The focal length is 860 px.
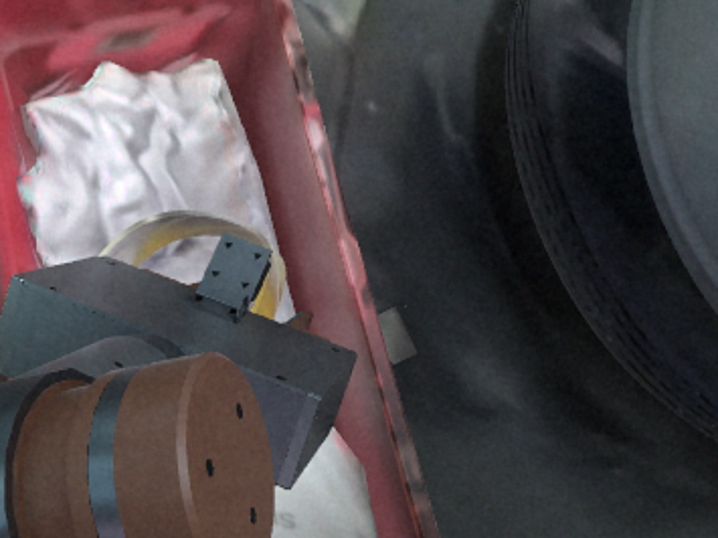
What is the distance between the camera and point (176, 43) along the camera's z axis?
596 millimetres

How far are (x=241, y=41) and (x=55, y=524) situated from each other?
0.481m

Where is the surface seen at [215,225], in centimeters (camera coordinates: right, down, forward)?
(-8.9, -2.7, 53.0)

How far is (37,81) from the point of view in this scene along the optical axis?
590mm

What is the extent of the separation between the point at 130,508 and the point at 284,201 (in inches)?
18.44

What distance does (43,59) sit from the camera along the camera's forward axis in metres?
0.569

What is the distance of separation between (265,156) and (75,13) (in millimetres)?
184

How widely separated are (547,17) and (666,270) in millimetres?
192

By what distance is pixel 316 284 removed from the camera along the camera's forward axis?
0.597m

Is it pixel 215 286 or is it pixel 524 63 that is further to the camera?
pixel 524 63

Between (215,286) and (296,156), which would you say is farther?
(296,156)

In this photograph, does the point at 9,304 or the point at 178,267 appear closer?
the point at 9,304

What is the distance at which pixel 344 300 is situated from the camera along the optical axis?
52.9cm

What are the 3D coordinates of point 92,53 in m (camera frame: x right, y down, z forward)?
(-0.180, -0.145, 0.578)

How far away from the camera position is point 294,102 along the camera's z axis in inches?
21.11

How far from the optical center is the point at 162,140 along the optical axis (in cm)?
57.6

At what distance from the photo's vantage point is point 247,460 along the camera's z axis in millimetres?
217
